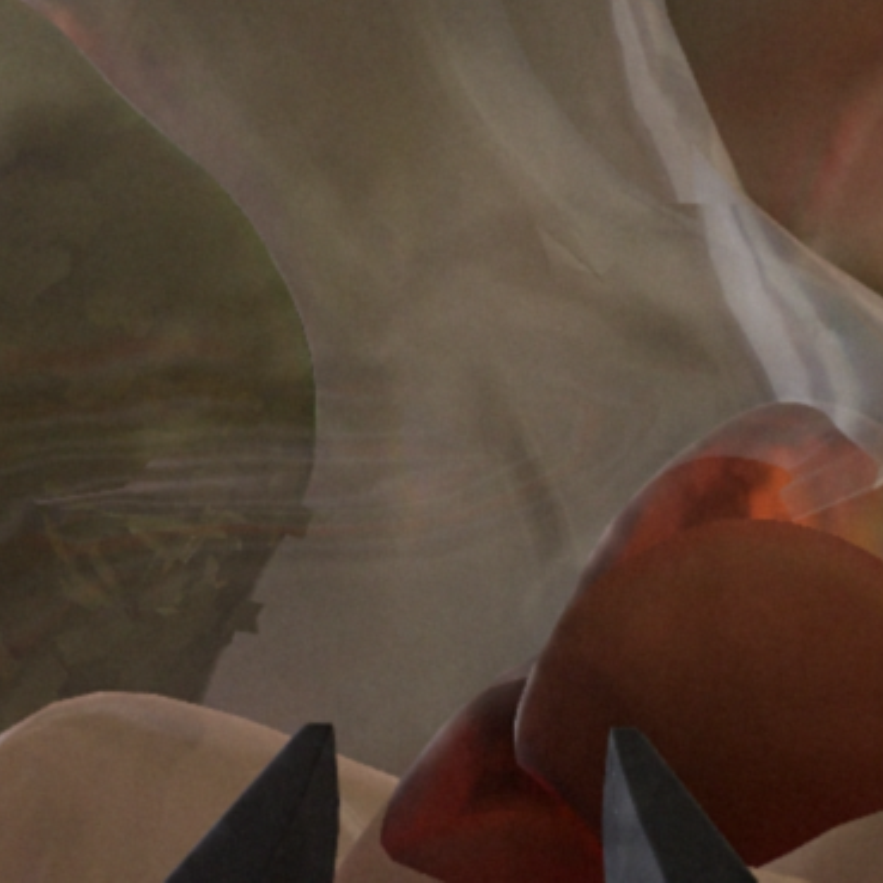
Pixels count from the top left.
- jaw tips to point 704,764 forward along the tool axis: 33mm
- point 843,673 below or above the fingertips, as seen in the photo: Above
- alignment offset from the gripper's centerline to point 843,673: Right: 56mm, then down: 23mm
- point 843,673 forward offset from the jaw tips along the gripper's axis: 43mm
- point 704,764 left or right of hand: Right
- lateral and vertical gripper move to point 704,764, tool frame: Right: 34mm, then down: 33mm
